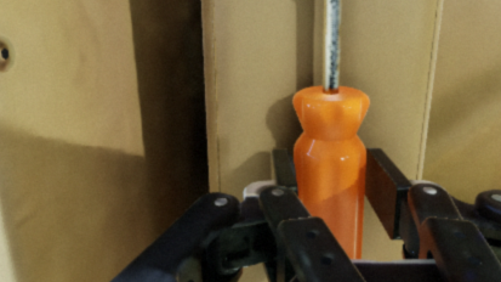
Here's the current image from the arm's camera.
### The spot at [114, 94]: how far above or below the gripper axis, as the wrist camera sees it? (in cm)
0.8 up

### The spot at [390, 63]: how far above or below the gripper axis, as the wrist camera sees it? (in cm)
4.6 up

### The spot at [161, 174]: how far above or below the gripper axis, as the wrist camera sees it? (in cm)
10.1 down

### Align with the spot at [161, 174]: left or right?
left

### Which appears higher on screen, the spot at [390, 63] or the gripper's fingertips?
The spot at [390, 63]

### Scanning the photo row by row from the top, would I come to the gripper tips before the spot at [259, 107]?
Nope

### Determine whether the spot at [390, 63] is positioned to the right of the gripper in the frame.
Yep

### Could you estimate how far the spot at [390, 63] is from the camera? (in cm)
16.0

